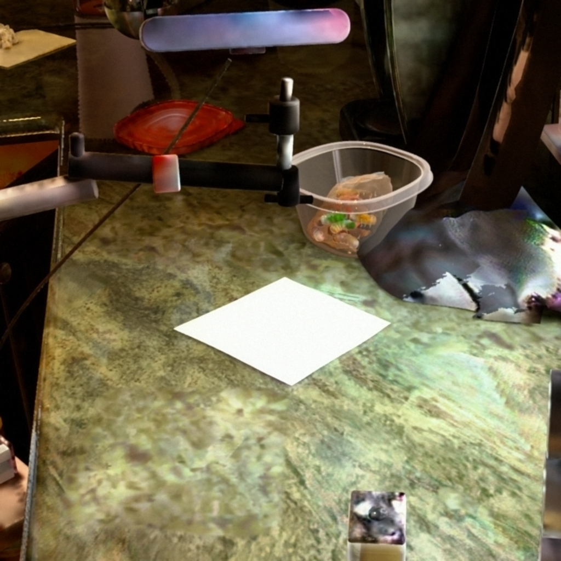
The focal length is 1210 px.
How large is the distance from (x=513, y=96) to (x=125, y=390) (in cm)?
49.5

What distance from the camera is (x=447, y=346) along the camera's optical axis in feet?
4.05

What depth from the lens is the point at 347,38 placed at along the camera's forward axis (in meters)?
2.06

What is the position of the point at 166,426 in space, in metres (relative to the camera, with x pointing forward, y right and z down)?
(1.147, -0.108, 0.138)

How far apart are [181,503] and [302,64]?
1.07 metres

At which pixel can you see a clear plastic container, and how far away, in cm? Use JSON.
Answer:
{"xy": [348, 227], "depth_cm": 136.0}

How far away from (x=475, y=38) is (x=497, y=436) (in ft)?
1.80

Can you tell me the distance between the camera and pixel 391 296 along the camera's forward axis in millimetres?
1326

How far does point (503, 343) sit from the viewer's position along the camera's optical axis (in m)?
1.23

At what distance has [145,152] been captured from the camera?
1.70 meters

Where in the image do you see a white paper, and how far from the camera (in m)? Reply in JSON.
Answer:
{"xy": [275, 341], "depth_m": 1.256}

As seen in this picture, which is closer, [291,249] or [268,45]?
[268,45]

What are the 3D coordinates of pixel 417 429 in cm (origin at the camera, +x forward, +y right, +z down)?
(111.9, 12.7, 13.8)

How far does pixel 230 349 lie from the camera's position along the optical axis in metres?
1.25

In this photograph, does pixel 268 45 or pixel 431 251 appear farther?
pixel 431 251

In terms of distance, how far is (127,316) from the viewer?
1.32 meters

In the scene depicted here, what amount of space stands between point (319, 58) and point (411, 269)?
2.473 feet

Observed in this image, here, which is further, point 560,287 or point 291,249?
point 291,249

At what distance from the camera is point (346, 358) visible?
122.8 cm
